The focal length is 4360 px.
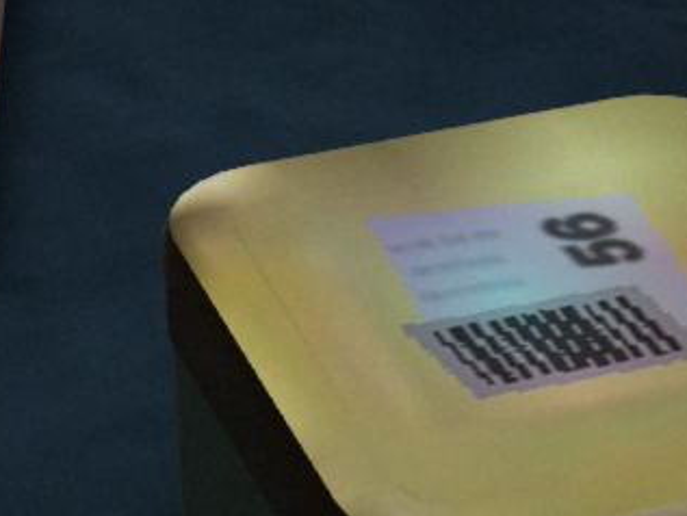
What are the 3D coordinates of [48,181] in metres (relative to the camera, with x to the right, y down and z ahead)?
(-0.041, -0.011, 0.602)

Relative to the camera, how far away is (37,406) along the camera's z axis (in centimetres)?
55.5

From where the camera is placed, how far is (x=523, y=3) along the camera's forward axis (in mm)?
642

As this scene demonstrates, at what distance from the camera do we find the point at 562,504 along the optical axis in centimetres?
43.3

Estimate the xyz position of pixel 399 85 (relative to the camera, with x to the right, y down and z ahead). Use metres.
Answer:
(0.008, -0.025, 0.622)

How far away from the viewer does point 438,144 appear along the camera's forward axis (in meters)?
0.493

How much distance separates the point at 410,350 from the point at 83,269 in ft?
0.429

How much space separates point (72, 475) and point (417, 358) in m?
0.096

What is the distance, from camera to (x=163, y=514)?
0.534 metres

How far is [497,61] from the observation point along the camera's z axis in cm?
62.7

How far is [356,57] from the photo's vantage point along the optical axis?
2.065 feet

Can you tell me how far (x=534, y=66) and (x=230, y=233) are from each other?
0.155 m

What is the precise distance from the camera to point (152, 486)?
539 mm

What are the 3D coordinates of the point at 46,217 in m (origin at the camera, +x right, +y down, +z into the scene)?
(-0.040, -0.005, 0.594)

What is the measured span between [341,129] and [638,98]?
4.57 inches

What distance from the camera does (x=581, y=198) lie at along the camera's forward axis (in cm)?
48.4

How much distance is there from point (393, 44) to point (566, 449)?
197mm
